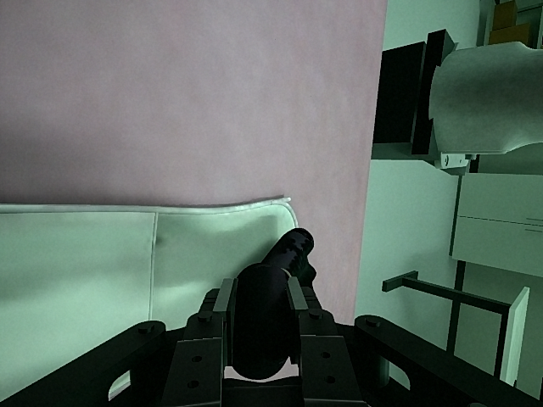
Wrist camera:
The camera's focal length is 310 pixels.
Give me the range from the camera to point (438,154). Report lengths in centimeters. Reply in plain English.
45.2 centimetres, roughly.
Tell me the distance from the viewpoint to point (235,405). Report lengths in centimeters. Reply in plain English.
I'd estimate 7.0 centimetres.
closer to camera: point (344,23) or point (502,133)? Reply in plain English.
Point (344,23) is closest.
